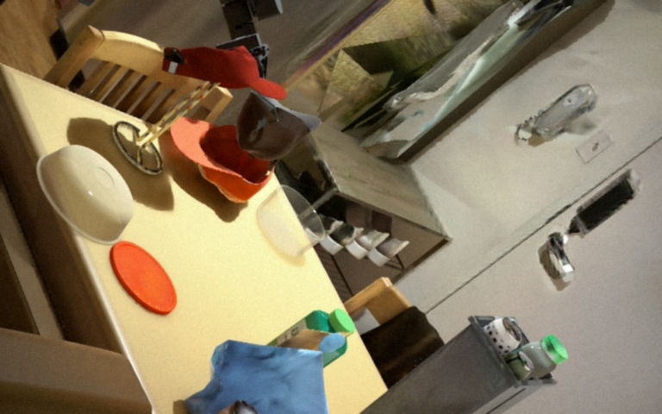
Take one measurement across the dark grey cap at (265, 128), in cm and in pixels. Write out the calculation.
Physical span: about 14.4 cm
Endpoints: (238, 117), (298, 143)
Apparent span = sqrt((298 - 238)^2 + (143 - 117)^2) = 65 px
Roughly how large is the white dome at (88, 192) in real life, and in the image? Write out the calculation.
Physical span: about 18.9 cm
Endpoints: (48, 153), (124, 228)
Apparent span = sqrt((124 - 48)^2 + (228 - 153)^2) = 107 px
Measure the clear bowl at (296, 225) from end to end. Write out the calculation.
Physical span: about 14.6 cm
Endpoints: (268, 196), (311, 247)
Apparent span = sqrt((311 - 268)^2 + (247 - 196)^2) = 67 px
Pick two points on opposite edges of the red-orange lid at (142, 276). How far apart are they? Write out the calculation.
Physical span: about 15.7 cm
Endpoints: (115, 244), (171, 311)
Apparent span = sqrt((171 - 115)^2 + (311 - 244)^2) = 87 px
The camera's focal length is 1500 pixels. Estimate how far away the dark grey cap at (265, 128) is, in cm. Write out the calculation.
Depth = focal length * physical span / apparent span = 1500 * 14.4 / 65 = 332.3 cm
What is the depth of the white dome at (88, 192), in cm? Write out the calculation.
Depth = focal length * physical span / apparent span = 1500 * 18.9 / 107 = 265.0 cm
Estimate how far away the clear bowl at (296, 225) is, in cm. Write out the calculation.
Depth = focal length * physical span / apparent span = 1500 * 14.6 / 67 = 326.9 cm
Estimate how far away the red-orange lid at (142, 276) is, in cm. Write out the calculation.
Depth = focal length * physical span / apparent span = 1500 * 15.7 / 87 = 270.7 cm
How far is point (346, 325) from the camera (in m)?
2.761
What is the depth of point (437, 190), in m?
5.001
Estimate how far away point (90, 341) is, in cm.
255.2
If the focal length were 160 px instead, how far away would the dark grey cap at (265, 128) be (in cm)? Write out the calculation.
Depth = focal length * physical span / apparent span = 160 * 14.4 / 65 = 35.4 cm
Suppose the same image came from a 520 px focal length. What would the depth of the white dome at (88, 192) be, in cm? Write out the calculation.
Depth = focal length * physical span / apparent span = 520 * 18.9 / 107 = 91.9 cm
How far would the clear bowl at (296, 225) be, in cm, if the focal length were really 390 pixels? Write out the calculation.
Depth = focal length * physical span / apparent span = 390 * 14.6 / 67 = 85.0 cm
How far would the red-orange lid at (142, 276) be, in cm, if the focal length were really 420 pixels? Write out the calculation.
Depth = focal length * physical span / apparent span = 420 * 15.7 / 87 = 75.8 cm
